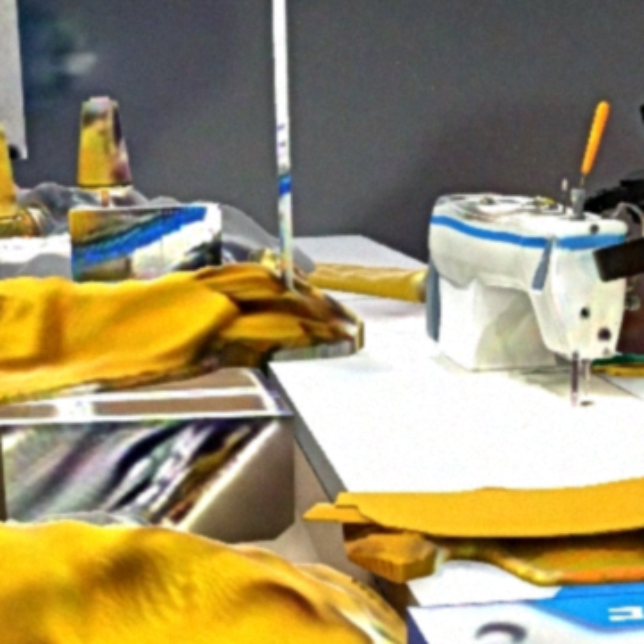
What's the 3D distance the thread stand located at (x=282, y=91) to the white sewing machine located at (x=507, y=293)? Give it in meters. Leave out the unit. 0.48
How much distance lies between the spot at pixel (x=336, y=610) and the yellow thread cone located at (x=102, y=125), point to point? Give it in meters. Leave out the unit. 1.67
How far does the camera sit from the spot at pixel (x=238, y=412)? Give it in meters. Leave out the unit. 1.59
